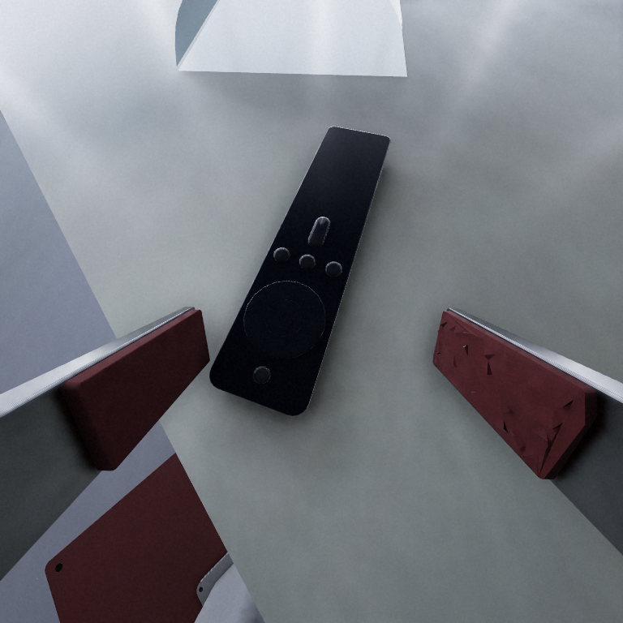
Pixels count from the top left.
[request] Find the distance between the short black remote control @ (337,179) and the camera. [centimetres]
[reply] 10.8 centimetres
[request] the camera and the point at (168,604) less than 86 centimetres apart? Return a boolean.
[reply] true
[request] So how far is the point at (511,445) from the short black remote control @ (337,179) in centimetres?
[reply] 11.7 centimetres
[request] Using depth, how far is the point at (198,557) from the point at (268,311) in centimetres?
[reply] 56.6 centimetres
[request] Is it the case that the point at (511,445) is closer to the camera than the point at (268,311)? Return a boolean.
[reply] true
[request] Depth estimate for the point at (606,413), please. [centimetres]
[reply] 3.4 centimetres
